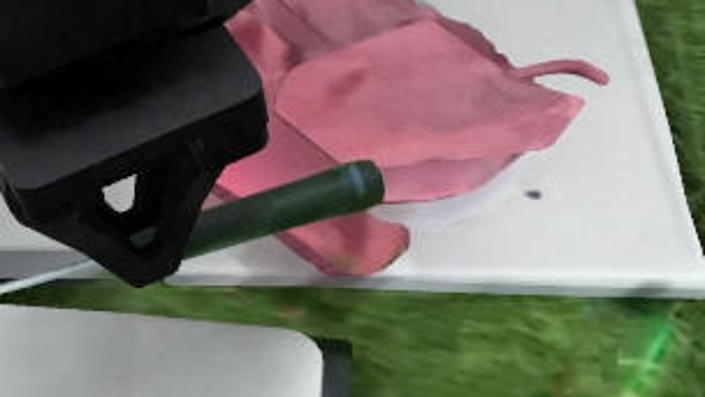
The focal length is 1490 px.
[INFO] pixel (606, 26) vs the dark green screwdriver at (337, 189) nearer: the dark green screwdriver at (337, 189)
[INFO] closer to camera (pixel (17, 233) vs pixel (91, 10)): pixel (91, 10)
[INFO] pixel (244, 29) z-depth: 62.0 cm
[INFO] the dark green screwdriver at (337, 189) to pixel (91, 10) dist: 15.2 cm
